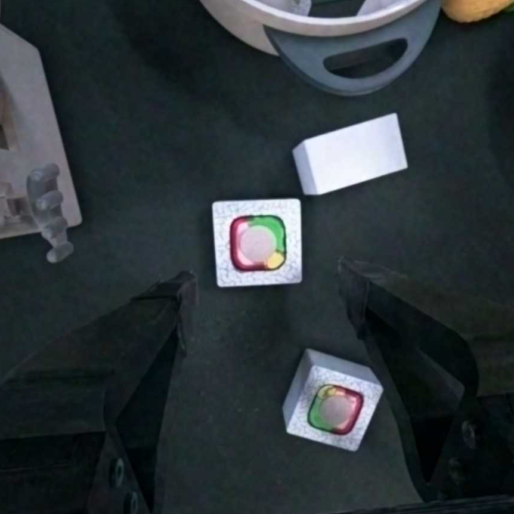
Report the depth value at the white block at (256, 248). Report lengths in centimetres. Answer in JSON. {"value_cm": 16.9}
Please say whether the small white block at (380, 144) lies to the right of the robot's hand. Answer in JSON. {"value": true}
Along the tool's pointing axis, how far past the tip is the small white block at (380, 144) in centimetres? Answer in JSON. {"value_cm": 2.8}
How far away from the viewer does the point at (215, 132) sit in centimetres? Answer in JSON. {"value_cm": 18.0}
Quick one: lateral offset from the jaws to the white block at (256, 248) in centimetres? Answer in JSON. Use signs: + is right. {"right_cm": -0.3}
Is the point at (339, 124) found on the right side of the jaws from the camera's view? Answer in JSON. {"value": true}
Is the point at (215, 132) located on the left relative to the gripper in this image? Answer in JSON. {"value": true}
